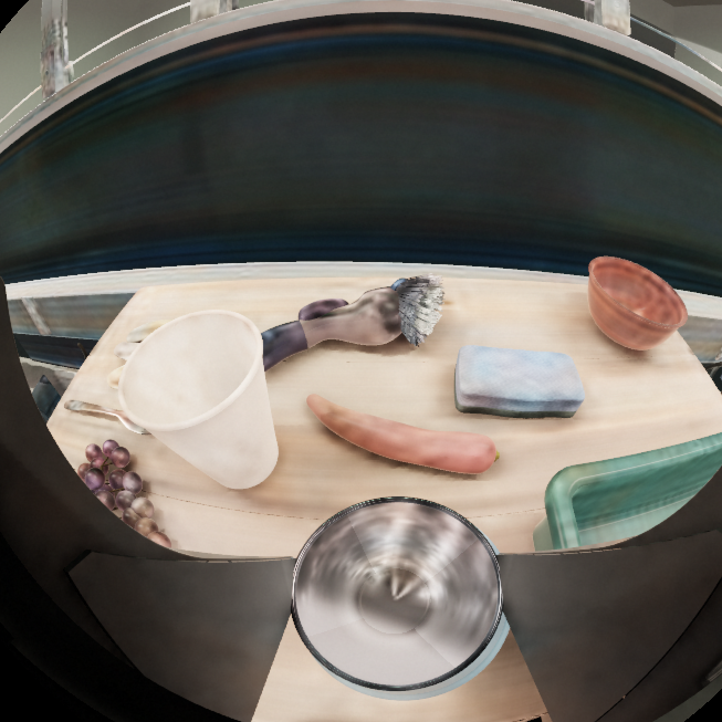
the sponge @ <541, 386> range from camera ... 25 centimeters.
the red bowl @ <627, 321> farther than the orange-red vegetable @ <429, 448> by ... 4 centimeters.
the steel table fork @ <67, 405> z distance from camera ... 28 centimeters.
